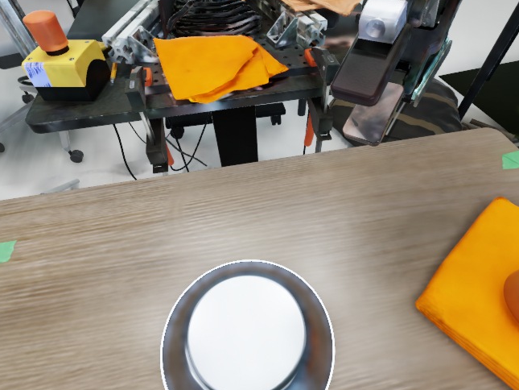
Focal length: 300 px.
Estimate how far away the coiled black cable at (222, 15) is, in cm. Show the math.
Physical size ≈ 14.8 cm
Opposite edges: (171, 17), (259, 15)
Size in pixels = √((259 - 171)² + (17 - 15)²) = 88 px
Depth = focal length × physical size / size in pixels = 300 × 14.8 / 88 = 50.5 cm
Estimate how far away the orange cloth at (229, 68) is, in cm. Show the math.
Physical size ≈ 17.6 cm
Opposite edges: (163, 71), (285, 66)
Size in pixels = √((285 - 163)² + (71 - 66)²) = 122 px
Depth = focal length × physical size / size in pixels = 300 × 17.6 / 122 = 43.3 cm
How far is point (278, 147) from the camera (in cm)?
138.5
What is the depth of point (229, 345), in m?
0.213
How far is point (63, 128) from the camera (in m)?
0.416
